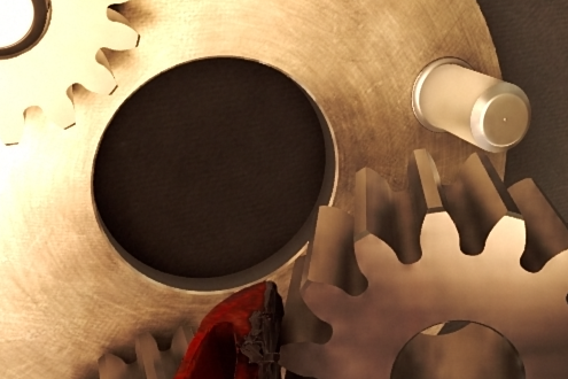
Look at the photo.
Quick one: fingertip distance to the gear at (32, 78) (cm)? 7.2 cm
